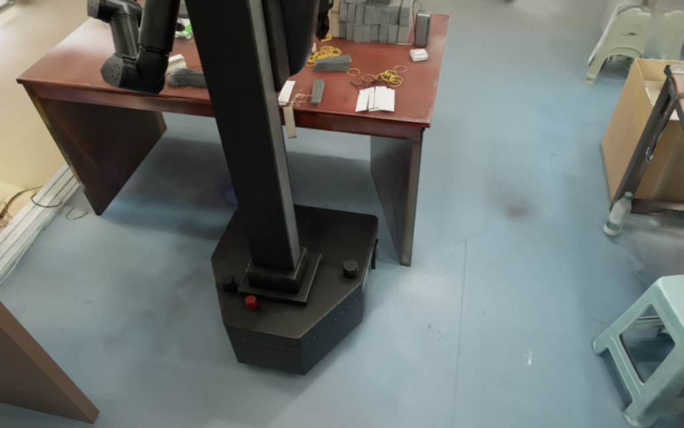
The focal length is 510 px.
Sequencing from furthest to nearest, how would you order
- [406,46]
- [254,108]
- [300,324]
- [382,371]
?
[406,46]
[382,371]
[300,324]
[254,108]

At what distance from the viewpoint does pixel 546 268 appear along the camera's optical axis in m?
2.17

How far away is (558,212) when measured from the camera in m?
2.39

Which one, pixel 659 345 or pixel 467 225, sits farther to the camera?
pixel 467 225

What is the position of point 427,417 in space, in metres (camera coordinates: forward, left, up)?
(1.750, -0.293, -0.695)

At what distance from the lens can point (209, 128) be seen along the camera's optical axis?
2958mm

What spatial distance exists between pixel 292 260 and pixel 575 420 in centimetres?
109.3

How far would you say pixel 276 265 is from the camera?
1709 millimetres

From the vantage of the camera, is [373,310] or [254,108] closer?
[254,108]

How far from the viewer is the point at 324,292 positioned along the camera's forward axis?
1780 millimetres

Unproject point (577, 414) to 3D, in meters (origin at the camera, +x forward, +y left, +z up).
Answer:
(1.736, -0.798, -0.680)

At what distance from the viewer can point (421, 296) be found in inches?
82.48

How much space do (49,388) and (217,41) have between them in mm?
1204

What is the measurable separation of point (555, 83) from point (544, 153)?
701 millimetres

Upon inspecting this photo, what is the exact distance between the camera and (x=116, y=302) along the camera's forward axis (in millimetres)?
2134

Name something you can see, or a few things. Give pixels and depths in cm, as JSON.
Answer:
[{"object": "water bottle", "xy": [618, 220], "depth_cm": 220.7}, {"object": "teal plastic stool", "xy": [660, 401], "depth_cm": 159.6}]

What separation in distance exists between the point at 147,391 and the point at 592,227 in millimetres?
1983

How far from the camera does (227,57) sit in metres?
1.17
